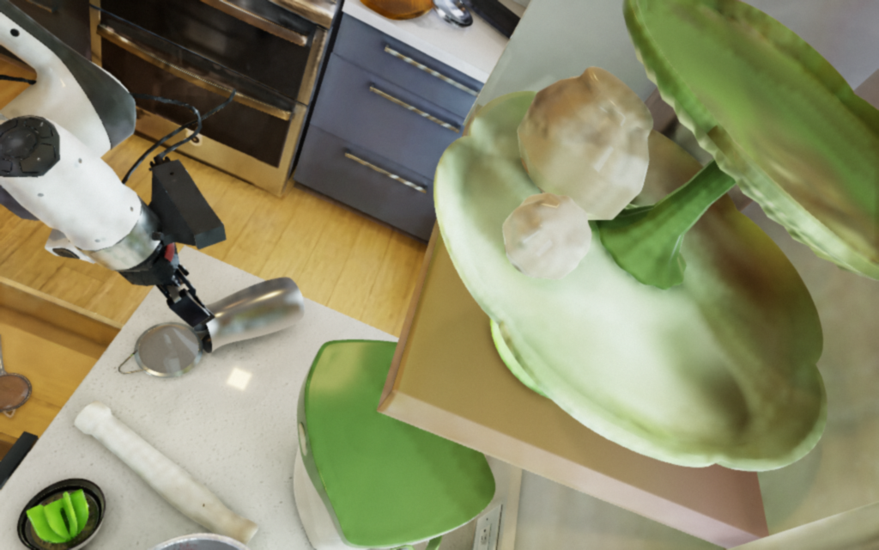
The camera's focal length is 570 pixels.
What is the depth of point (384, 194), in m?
2.295
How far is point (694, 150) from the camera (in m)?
0.494
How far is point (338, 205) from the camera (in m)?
2.486
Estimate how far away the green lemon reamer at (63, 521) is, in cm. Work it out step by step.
Physical size ~ 5.1 cm
Edge pixels: (54, 501), (72, 539)
Size in the image = sqrt((72 - 54)**2 + (539 - 501)**2) = 42 px
Distance = focal length * physical size / size in the image = 570 * 5.1 / 42 = 69.2 cm
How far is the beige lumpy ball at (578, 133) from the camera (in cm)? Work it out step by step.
Physical size ~ 8.6 cm
Edge pixels: (530, 105), (646, 173)
Size in the image = sqrt((646 - 530)**2 + (173 - 105)**2) = 134 px
Distance = focal length * physical size / size in the image = 570 * 8.6 / 134 = 36.6 cm
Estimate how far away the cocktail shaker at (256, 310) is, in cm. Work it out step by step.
Physical size ~ 17.2 cm
Edge pixels: (197, 330), (302, 295)
Size in the image = sqrt((302 - 197)**2 + (330 - 295)**2) = 111 px
Distance = focal length * physical size / size in the image = 570 * 17.2 / 111 = 88.3 cm
